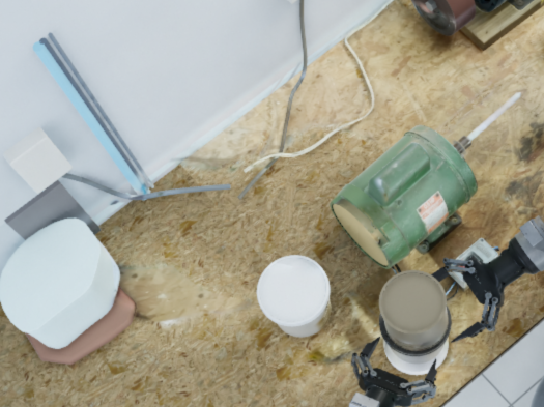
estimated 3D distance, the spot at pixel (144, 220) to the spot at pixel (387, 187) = 2 feet
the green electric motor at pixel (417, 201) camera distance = 5 feet
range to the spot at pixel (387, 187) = 5 feet
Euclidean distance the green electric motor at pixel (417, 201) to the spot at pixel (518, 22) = 2 feet
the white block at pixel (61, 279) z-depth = 5 feet
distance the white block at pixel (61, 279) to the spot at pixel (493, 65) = 3 feet
